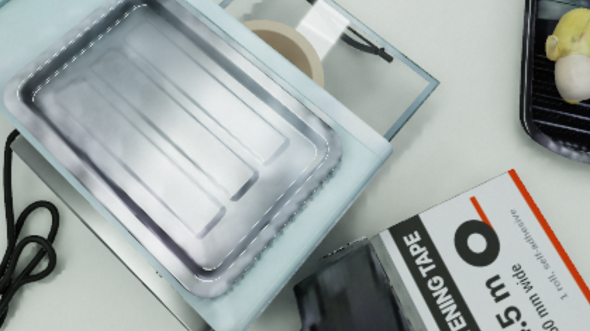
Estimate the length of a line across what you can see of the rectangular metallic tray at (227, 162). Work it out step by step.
Physical span ~ 15.0 cm
Edge pixels: (100, 204), (246, 57)
Span in pixels = sqrt((246 - 100)**2 + (204 - 57)**2) = 207 px
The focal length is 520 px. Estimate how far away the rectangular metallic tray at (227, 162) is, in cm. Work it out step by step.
Depth = focal length * physical span / span in pixels = 520 * 15.0 / 207 = 37.7 cm
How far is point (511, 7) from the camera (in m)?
0.670
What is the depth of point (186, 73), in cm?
41.3
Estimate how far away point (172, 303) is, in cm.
36.2
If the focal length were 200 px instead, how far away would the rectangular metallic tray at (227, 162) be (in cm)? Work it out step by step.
Depth = focal length * physical span / span in pixels = 200 * 15.0 / 207 = 14.5 cm
